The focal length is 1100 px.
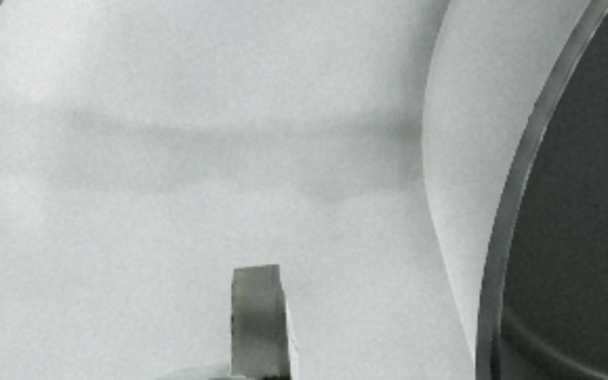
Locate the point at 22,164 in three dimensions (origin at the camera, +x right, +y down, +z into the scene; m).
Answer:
(-0.062, -0.006, 0.241)

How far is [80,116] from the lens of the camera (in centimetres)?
23.9

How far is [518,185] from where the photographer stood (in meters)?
0.133

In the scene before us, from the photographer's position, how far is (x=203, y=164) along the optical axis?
0.245 metres

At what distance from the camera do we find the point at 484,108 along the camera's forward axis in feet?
0.552

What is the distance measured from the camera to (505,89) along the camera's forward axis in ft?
0.519

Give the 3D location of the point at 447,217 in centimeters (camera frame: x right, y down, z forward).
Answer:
(2.5, 0.5, 19.3)

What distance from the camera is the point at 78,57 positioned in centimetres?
23.5

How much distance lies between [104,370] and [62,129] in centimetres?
5.9

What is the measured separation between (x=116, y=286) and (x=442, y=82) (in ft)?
0.295

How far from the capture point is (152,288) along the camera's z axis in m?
0.252

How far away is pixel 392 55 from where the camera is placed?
0.789 ft

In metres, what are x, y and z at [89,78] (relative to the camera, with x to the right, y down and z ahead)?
(-0.046, -0.024, 0.237)

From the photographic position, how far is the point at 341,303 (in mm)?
257
